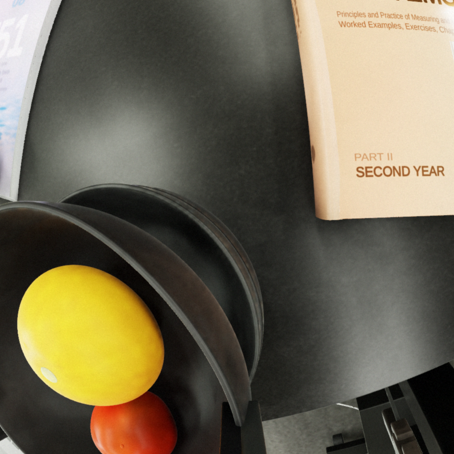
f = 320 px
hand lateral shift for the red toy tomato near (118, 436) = Left 59 mm
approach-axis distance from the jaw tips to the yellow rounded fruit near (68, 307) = 10 mm
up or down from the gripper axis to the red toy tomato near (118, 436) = Down
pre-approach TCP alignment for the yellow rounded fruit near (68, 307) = Left 66 mm, up 41 mm
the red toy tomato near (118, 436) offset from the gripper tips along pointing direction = 18 mm
